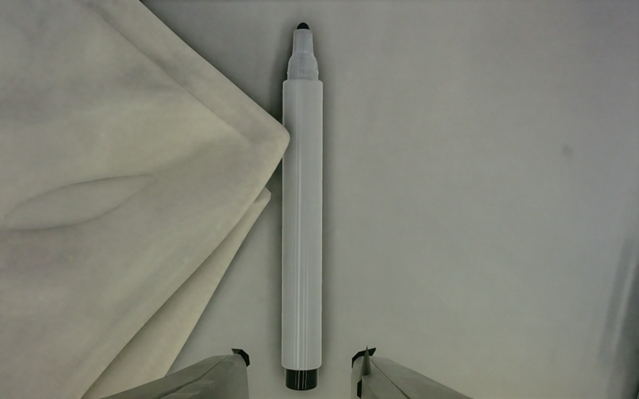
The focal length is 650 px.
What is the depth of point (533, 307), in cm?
15.8
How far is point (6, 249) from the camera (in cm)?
14.1
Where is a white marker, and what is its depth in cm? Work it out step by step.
Position in the image: (304, 299)
Endpoints: (301, 390), (303, 22)
Apparent span = sqrt((303 - 301)^2 + (390 - 22)^2) = 368 px
True span: about 8.5 cm
Depth = focal length * true span / apparent span = 650 * 8.5 / 368 = 15.0 cm
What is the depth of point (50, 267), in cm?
13.6
